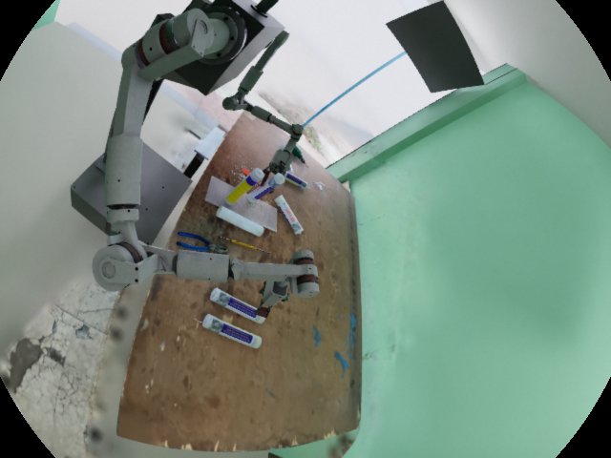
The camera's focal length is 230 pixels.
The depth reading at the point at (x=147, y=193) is 1.09 m.
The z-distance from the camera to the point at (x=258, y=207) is 1.10 m.
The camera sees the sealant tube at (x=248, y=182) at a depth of 0.87 m.
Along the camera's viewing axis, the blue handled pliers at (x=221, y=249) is 0.84 m out.
